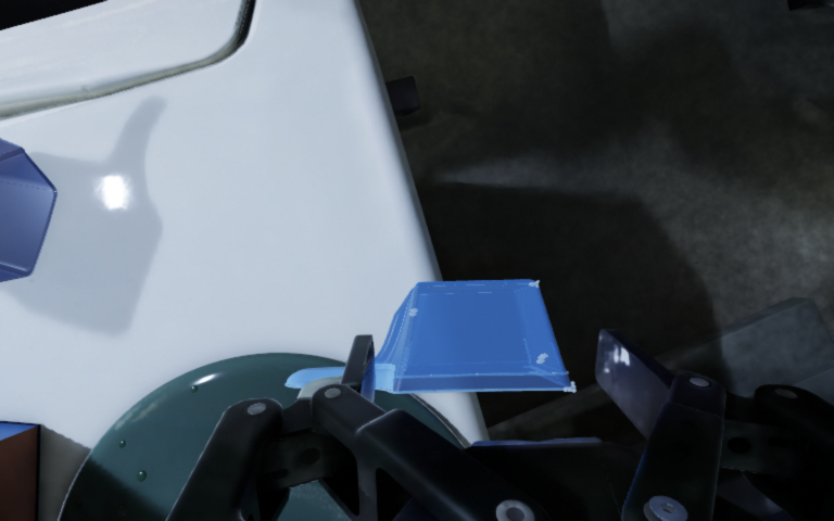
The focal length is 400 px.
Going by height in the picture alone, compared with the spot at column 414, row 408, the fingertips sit higher.
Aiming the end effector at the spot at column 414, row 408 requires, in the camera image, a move down.
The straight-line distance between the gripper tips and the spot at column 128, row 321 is 0.191 m.
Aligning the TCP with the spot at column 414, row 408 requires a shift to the left.
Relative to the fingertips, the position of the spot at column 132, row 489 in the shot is lower.
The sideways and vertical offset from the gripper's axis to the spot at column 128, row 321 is 0.183 m to the left and 0.012 m down.
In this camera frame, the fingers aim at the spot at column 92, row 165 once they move up.
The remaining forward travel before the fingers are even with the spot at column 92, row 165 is 0.080 m.
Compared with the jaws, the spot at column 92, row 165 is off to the left.
